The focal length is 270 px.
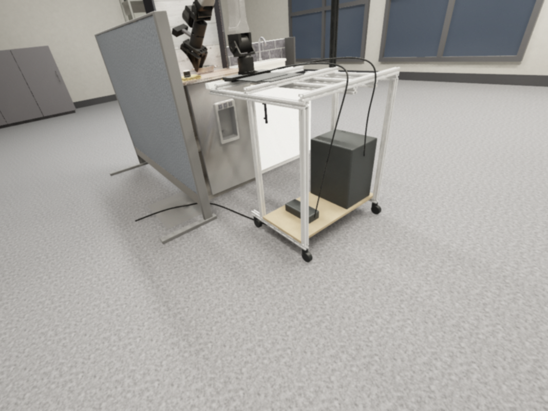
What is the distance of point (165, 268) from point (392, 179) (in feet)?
4.027

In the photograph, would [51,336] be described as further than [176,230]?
No

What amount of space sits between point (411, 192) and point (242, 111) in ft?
3.056

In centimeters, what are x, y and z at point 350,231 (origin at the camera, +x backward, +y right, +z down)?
(-117.0, 31.4, 11.1)

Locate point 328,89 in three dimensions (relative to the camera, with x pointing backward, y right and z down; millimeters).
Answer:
(-770, 148, -321)

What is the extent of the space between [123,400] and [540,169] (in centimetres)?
205.3

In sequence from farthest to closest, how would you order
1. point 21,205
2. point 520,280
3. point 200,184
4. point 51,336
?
1. point 21,205
2. point 200,184
3. point 520,280
4. point 51,336

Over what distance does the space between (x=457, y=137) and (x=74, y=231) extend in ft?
7.912

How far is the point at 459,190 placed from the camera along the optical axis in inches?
54.69

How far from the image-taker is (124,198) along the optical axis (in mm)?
1558

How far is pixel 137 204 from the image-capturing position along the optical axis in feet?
4.857

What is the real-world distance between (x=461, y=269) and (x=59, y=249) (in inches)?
64.06

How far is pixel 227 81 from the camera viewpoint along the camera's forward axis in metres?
1.052

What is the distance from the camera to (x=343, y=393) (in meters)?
0.662

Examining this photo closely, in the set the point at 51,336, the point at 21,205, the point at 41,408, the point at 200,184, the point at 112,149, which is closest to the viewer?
the point at 41,408

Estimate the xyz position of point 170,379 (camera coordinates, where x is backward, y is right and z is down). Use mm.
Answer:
(-697, -272, 458)

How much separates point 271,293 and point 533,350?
2.257ft

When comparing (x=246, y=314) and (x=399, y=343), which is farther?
(x=246, y=314)

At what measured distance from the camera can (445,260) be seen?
1.006 meters

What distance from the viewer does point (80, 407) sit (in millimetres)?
647

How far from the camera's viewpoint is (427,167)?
161.3 cm

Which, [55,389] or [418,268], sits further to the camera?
[418,268]

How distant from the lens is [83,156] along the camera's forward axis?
224.7 centimetres
